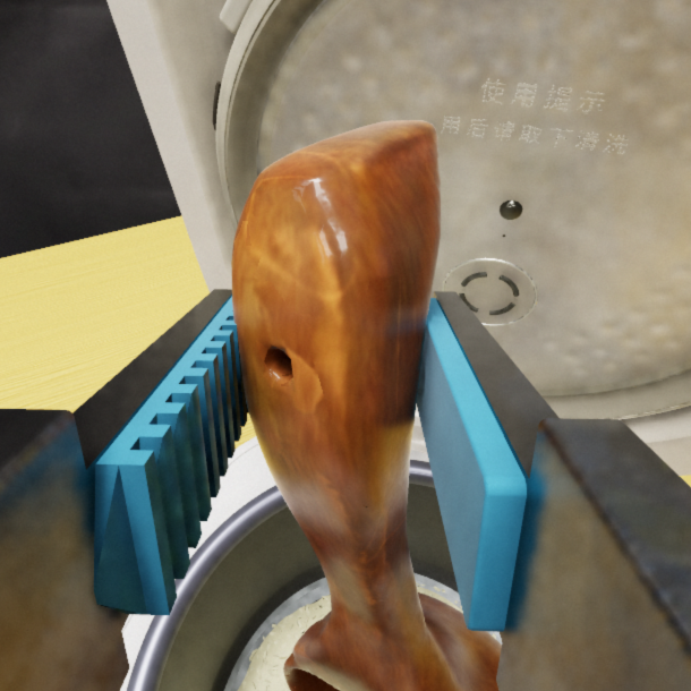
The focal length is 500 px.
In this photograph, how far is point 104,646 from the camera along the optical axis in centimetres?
4.1

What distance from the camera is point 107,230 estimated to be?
1.201 metres

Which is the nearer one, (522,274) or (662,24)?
(662,24)

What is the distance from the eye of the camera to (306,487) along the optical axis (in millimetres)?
75

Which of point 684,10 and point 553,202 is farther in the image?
point 553,202

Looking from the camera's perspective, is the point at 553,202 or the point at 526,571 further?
the point at 553,202

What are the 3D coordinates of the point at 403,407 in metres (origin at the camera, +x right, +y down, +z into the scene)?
(0.008, 0.008, 0.069)

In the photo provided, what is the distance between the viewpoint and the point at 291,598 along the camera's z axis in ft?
1.037

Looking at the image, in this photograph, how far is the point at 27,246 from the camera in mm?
1167

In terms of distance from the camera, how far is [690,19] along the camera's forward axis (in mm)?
113

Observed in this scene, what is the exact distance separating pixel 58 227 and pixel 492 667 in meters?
1.295

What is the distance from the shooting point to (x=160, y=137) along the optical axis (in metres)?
0.167

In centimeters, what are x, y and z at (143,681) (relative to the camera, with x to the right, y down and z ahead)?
(-7.8, 12.9, 19.4)

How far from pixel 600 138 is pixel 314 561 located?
0.274 m

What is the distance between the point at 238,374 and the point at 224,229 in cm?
13.8

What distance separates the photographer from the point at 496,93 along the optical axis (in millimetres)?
138

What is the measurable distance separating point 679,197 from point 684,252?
2.1cm

